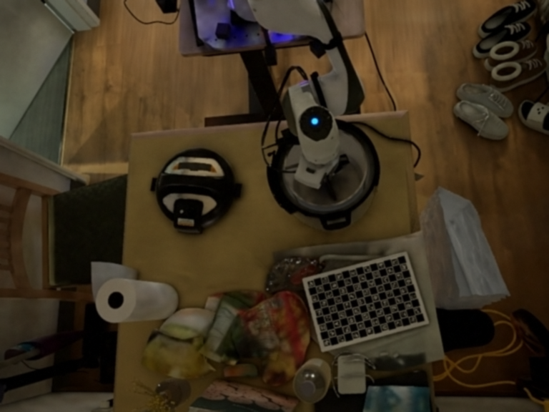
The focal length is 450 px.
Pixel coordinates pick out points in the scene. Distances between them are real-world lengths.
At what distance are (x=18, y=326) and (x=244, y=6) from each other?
153.5 cm

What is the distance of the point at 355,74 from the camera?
0.964 metres

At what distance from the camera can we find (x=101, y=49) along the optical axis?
100.37 inches

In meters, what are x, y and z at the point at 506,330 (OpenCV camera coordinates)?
(0.970, 0.518, 1.885)

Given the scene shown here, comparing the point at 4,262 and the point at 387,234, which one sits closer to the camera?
the point at 387,234

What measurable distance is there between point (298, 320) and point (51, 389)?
142.1 centimetres

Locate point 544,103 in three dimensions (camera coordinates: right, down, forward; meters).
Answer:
(1.239, -0.471, 2.071)

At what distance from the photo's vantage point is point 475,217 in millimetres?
1579

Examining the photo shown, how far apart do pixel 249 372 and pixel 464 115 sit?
1.524 metres

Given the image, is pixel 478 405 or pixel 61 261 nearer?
pixel 478 405

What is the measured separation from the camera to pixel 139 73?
8.110 feet

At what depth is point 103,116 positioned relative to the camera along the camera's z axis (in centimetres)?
244.7

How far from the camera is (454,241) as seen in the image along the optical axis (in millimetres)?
1951

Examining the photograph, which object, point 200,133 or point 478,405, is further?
point 478,405

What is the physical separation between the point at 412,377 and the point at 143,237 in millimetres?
880

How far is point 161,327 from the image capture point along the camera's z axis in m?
1.310

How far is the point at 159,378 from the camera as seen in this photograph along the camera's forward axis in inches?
51.52
